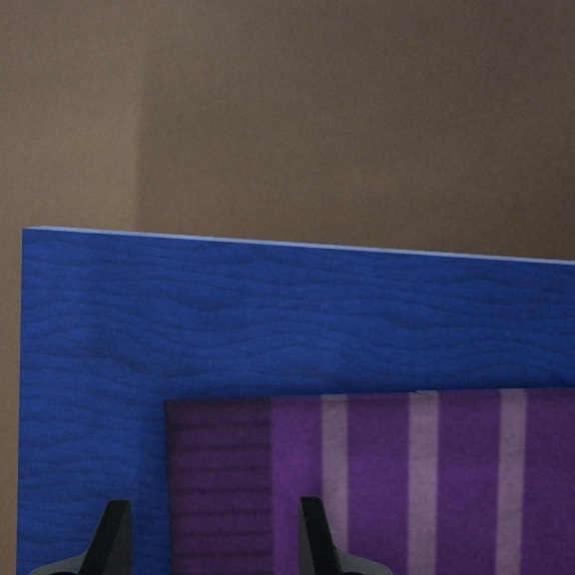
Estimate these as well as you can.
Where does point (10, 152) lie vertically with respect to the gripper's line of approach, according to the wrist camera? In meters, please. Tell me briefly.
Target offset 0.111 m up.
Sideways distance, fingertips to point (10, 152)? In meters, please. Tell me briefly.
Should be 0.096 m to the left.
What's the forward offset of point (10, 152) from the fingertips along the tool axis? In meters, please. Tell me briefly.
0.118 m.
